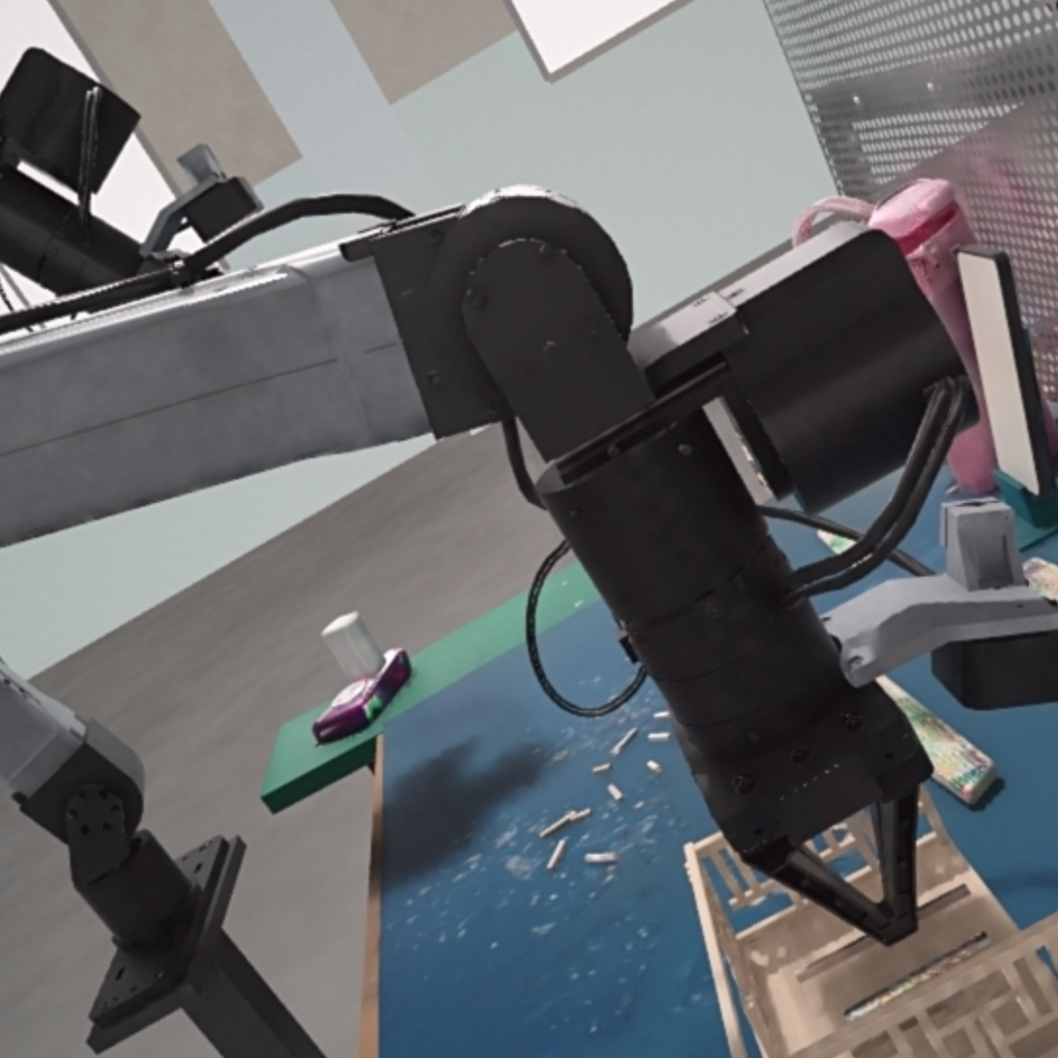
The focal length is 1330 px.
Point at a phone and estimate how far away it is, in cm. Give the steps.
Location: (1024, 441)
Edges: (981, 246), (1030, 494)
Size in pixels = sqrt((1030 - 981)^2 + (494 - 246)^2) = 253 px
True size ≈ 15.3 cm
Distance from the camera = focal length * true size / size in pixels = 1330 * 15.3 / 253 = 80.4 cm
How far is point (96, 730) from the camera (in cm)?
93.1
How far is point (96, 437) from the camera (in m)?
0.37
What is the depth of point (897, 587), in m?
0.45
